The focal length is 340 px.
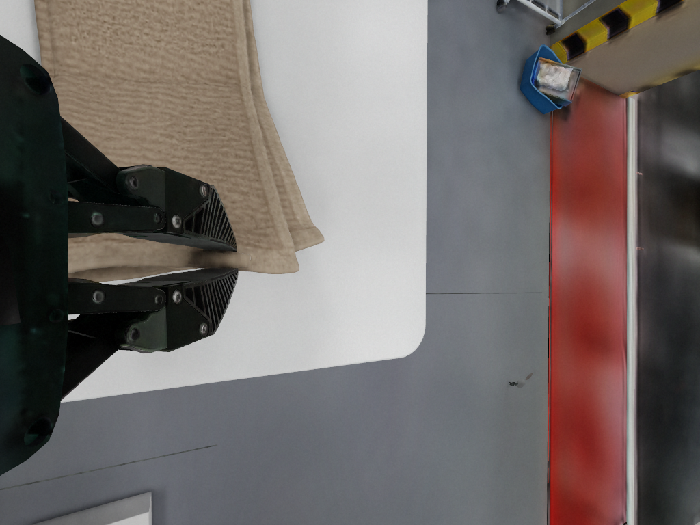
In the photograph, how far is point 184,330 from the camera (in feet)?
0.444

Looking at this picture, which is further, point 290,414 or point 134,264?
point 290,414

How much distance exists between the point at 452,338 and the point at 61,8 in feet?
4.929

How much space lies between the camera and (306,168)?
0.359 m

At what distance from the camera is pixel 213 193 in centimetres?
16.0

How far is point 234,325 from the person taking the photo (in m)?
0.324

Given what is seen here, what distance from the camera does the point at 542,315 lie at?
70.27 inches

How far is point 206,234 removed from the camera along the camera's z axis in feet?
0.499

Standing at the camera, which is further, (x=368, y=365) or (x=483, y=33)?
(x=483, y=33)

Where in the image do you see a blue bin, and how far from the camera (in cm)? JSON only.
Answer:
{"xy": [528, 91], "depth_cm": 170.3}

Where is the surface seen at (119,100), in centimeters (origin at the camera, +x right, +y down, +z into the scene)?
(-18.2, -12.8, 26.6)

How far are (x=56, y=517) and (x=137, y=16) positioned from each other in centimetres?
118.6

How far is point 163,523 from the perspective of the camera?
973 millimetres

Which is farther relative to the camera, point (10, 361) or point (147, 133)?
point (147, 133)

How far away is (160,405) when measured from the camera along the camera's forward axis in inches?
38.39

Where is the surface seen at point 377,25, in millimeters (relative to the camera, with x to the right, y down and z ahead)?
(32, -281, 400)

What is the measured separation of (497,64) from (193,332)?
6.492 feet
